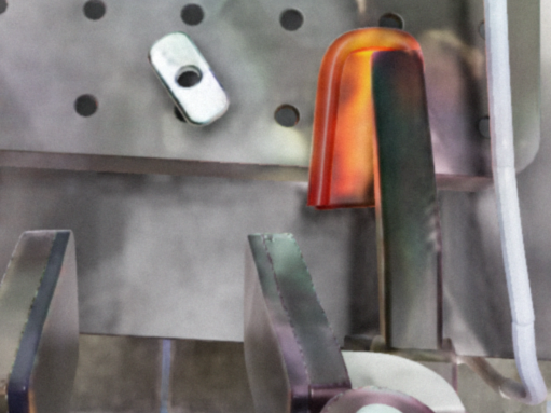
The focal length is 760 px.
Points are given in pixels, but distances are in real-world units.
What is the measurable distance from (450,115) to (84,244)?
0.100 metres

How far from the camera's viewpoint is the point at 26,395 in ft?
0.248

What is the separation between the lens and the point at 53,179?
198 mm

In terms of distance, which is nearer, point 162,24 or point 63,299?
point 63,299

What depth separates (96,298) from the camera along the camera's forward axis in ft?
0.648

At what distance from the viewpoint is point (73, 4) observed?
18.9 cm

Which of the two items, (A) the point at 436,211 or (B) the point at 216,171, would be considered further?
(B) the point at 216,171

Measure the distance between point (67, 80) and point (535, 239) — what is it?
13.0cm

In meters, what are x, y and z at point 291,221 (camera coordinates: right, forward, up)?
(0.004, 0.205, -0.004)

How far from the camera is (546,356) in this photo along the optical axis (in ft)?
0.691

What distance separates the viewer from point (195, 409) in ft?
3.356

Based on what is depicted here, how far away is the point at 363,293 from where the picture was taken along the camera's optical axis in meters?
0.206

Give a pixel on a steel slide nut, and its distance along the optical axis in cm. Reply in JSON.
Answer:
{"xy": [197, 97], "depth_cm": 18.6}

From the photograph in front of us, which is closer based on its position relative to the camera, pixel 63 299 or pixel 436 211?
pixel 63 299

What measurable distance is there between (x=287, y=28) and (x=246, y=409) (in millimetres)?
891

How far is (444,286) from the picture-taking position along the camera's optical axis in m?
0.209

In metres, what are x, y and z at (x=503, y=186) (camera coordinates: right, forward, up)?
(0.052, 0.183, 0.005)
